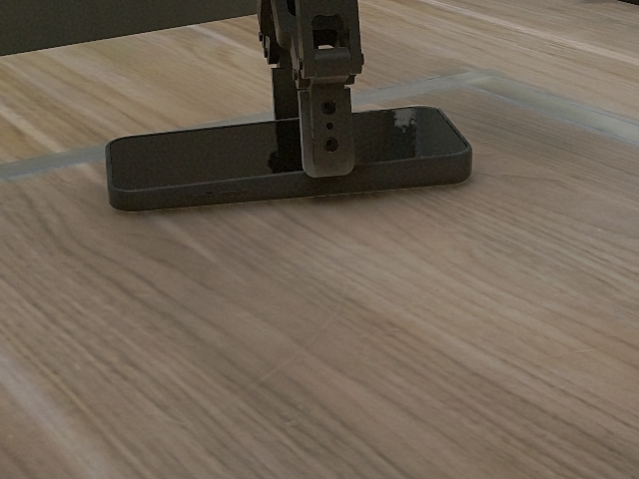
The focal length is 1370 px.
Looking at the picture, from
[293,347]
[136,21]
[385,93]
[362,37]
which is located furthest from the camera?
[136,21]

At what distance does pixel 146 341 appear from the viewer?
48.3 cm

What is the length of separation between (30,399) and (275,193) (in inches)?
7.48

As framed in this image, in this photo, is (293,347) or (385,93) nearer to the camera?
(293,347)

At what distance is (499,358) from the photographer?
0.464 m

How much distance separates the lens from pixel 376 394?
0.443 m

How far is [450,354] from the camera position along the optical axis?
468mm

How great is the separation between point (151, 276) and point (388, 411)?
5.56 inches

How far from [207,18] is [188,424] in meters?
1.874

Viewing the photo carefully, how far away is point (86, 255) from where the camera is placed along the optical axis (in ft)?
1.829

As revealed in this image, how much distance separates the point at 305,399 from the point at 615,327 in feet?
0.389

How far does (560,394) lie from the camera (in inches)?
17.32

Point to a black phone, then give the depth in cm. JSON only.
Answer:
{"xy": [205, 175], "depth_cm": 60.9}

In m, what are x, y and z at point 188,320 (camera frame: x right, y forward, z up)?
(-0.048, 0.498, -0.030)

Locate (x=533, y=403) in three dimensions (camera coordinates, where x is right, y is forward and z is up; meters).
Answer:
(0.068, 0.435, -0.052)

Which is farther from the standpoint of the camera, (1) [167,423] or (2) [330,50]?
(2) [330,50]

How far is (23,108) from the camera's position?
756 mm

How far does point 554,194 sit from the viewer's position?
60.8 cm
